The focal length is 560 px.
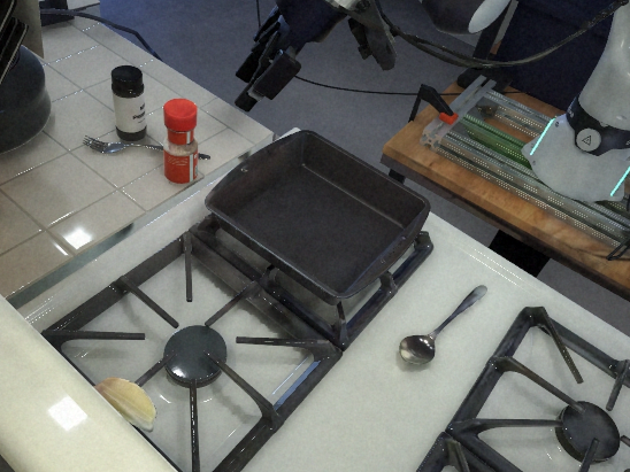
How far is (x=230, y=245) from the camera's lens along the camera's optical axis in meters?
0.77

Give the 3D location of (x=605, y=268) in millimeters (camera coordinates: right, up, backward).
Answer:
(474, -52, -921)

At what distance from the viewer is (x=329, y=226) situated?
74.2 cm

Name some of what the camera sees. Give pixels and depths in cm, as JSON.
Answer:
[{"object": "burner grate", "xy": [461, 433], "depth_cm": 60.2}, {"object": "dark baking pan", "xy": [304, 185], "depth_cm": 78.8}, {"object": "red spice shaker", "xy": [186, 164], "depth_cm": 76.1}]

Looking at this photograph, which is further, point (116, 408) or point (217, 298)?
point (217, 298)

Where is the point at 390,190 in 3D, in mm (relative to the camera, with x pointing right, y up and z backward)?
(102, 62, -756)

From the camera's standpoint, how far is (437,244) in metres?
0.80

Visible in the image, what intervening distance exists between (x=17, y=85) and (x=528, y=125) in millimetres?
924

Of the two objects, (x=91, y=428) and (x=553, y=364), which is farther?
(x=553, y=364)

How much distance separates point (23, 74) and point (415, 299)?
603mm

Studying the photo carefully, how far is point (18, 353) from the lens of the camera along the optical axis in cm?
31.1

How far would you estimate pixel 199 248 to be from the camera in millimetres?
710

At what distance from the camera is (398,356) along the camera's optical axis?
663 millimetres

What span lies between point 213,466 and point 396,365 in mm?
232

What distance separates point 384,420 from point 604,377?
0.988ft

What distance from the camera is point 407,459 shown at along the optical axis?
0.58m

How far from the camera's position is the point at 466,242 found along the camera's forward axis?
2.609 ft

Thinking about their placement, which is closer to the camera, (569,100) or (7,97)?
(7,97)
